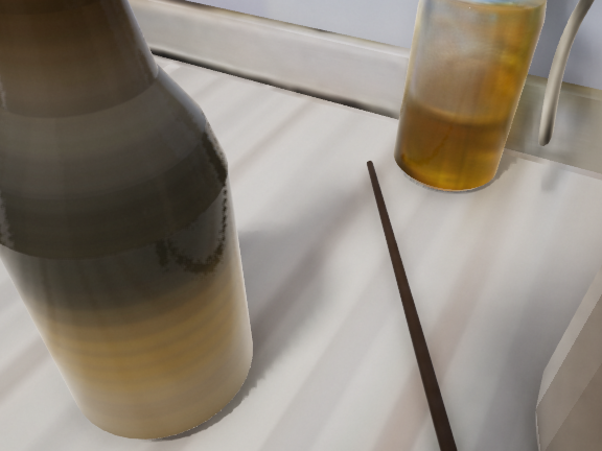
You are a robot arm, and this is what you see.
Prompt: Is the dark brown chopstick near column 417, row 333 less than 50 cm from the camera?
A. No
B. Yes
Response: B. Yes

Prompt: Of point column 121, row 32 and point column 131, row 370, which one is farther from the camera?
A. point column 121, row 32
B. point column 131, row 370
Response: B. point column 131, row 370

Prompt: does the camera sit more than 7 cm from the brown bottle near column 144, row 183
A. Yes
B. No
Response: A. Yes

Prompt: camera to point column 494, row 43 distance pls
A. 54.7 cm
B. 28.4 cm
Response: B. 28.4 cm

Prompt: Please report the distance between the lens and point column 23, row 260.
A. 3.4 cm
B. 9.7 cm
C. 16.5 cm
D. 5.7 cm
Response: C. 16.5 cm

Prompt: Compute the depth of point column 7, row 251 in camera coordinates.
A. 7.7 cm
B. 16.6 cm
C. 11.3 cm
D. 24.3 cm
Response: B. 16.6 cm

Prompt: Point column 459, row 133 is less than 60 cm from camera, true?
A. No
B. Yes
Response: B. Yes

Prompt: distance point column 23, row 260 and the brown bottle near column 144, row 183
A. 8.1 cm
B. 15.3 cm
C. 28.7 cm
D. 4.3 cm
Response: D. 4.3 cm

